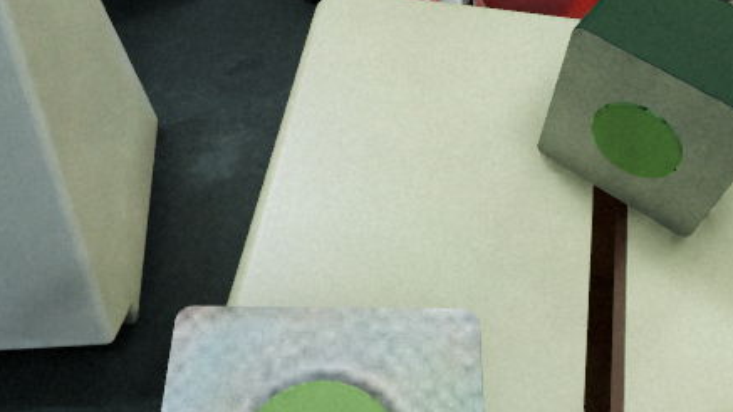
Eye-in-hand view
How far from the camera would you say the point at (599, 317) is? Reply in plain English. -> Seen from the camera, the point at (599, 317) lies at a depth of 23.1 cm.
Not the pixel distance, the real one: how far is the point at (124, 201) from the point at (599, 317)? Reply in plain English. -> distance from the point at (124, 201) to the point at (599, 317) is roughly 17.0 cm
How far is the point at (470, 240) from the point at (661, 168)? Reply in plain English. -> The estimated distance from the point at (661, 168) to the point at (470, 240) is 3.9 cm.
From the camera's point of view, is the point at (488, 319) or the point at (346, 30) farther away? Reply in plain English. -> Measured from the camera, the farther of the point at (346, 30) and the point at (488, 319) is the point at (346, 30).
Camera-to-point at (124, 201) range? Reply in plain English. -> Relative to the camera, the point at (124, 201) sits at a depth of 24.9 cm.
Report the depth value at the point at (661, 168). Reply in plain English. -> Looking through the camera, the point at (661, 168) is about 13.0 cm away.
